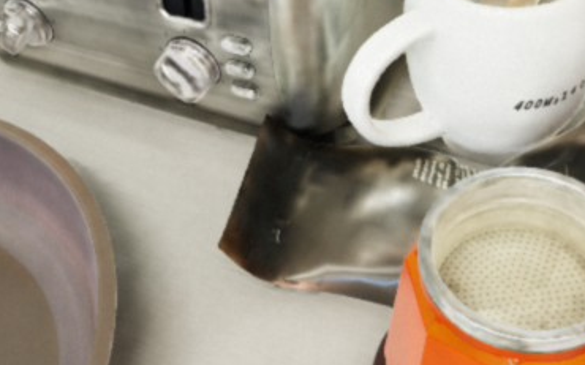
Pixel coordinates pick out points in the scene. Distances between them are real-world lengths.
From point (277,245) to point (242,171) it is 7.8 centimetres.
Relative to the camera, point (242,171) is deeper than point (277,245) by 6.5 centimetres.
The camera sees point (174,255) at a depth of 43.3 centimetres.
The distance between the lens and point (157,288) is 42.0 centimetres.
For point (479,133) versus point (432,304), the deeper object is point (479,133).
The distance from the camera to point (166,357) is 39.3 centimetres.
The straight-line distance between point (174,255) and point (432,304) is 19.6 centimetres.
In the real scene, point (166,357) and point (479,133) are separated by 19.0 centimetres, point to point.
